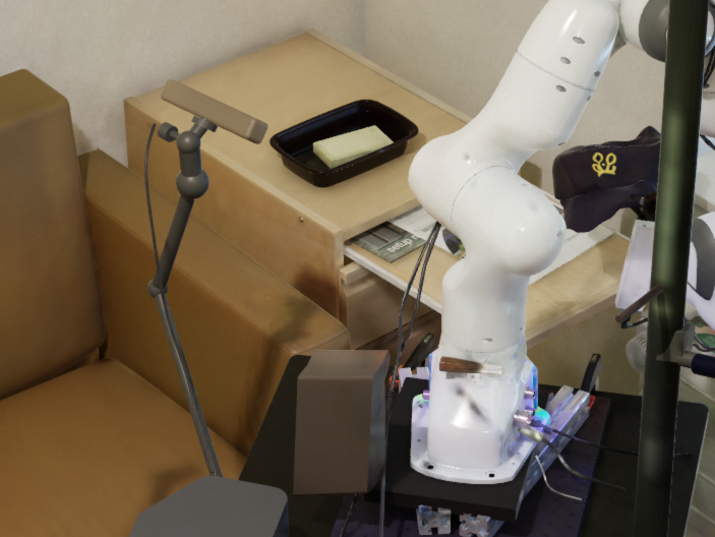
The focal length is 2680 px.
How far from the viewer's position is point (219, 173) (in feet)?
14.206

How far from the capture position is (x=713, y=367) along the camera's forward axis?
124.78 inches

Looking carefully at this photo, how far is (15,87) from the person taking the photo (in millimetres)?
4260

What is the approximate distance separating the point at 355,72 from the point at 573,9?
4.171ft

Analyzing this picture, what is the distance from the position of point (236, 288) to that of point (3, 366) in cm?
45.5

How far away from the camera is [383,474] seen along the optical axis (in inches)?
135.39

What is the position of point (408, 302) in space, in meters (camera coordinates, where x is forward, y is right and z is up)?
(4.286, 0.081, -0.054)

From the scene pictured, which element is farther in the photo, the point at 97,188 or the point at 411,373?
the point at 97,188

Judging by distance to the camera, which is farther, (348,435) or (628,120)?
(628,120)

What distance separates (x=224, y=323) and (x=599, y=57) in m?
0.967

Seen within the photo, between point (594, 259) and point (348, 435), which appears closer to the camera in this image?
point (348, 435)

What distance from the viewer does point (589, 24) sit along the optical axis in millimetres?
3309

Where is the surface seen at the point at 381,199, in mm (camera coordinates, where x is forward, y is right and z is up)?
(4215, 38, 108)

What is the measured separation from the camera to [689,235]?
311.6 centimetres

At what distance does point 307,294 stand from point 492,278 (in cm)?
91.2

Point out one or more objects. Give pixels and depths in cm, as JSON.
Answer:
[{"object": "black tray", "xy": [359, 116], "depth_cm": 438.6}, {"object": "dark navy cap", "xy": [582, 169], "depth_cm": 392.5}, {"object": "brown case", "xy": [343, 397], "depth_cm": 336.4}]

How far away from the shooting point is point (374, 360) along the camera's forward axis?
3.357 metres

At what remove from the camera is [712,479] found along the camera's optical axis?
4.173m
